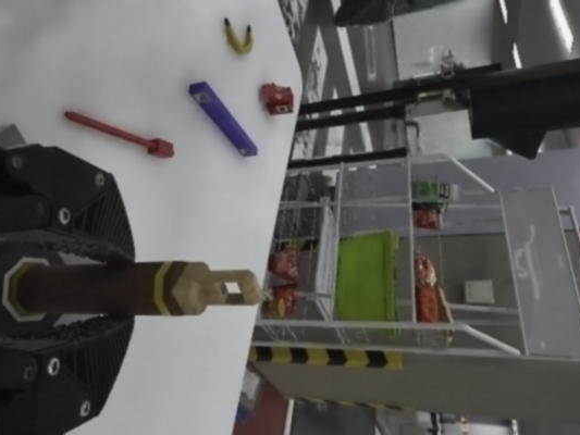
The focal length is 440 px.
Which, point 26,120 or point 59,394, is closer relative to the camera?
point 59,394

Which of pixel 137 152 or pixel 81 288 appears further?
pixel 137 152

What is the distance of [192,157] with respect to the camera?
0.428m

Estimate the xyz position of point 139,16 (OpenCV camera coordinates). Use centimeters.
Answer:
(-12.6, -16.8, 36.4)

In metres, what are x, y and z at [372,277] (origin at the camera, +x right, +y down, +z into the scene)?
(0.291, 0.214, 1.576)

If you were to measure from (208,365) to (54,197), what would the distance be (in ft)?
1.123

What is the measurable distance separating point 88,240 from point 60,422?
5.4 centimetres

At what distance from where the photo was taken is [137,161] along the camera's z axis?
34.9 cm

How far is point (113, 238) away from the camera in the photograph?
0.162m

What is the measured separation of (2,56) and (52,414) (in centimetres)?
21.4

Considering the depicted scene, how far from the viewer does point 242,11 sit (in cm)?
56.9

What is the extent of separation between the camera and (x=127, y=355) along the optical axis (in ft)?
1.060

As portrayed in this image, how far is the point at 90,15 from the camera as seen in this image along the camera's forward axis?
311 mm

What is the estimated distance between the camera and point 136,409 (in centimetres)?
32.8

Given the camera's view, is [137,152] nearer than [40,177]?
No

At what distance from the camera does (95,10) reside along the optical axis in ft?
1.034

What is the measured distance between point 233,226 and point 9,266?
31.2cm
